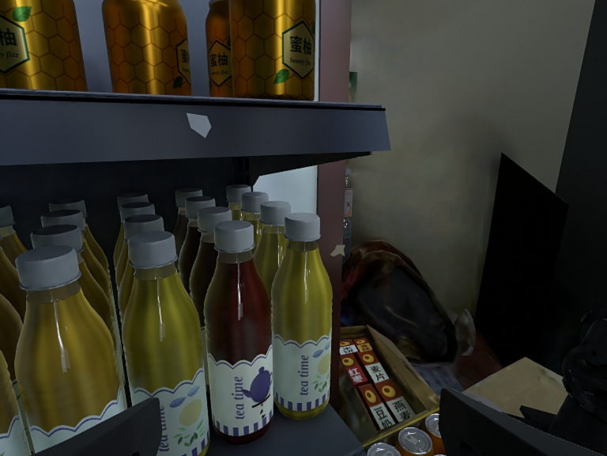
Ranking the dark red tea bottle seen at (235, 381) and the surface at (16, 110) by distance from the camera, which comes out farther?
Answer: The dark red tea bottle seen at (235, 381).
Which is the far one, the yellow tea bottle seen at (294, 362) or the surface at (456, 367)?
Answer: The surface at (456, 367).
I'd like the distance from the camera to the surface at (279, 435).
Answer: 34.6 centimetres.
